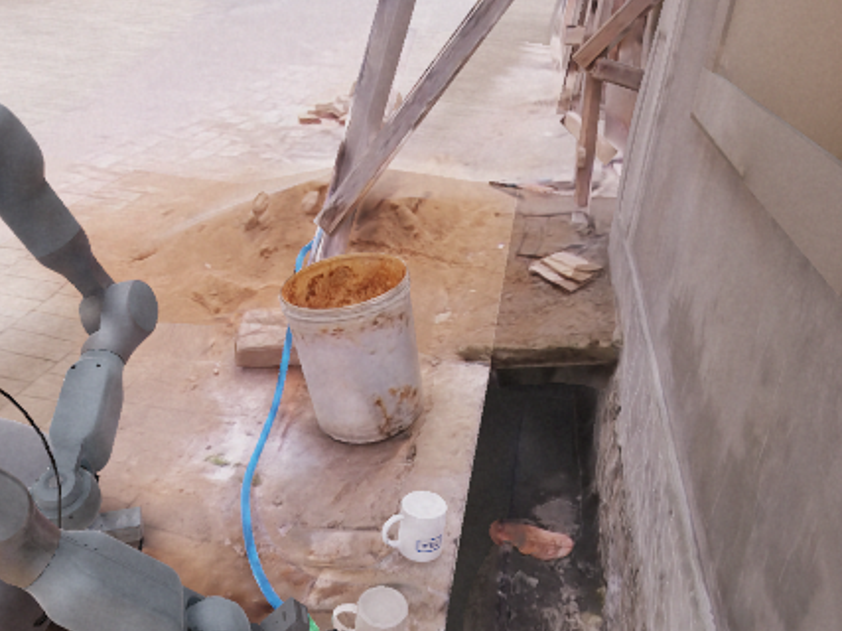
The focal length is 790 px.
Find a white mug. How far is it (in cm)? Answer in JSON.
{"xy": [387, 618], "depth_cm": 126.5}
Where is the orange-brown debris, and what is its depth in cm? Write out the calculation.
Pixel: (553, 537)
Edges: (491, 525), (572, 548)
Size in the image = √((572 - 491)² + (548 - 525)²) = 84 px
Actual size ≈ 21.6 cm
Depth = focal length × actual size / size in the image = 790 × 21.6 / 84 = 203.1 cm
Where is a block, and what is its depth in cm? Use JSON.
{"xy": [249, 350], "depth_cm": 212.9}
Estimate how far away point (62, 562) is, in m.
0.86
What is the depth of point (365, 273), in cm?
197.7
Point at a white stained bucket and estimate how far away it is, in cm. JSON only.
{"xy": [342, 336], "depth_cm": 171.8}
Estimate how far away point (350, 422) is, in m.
1.84
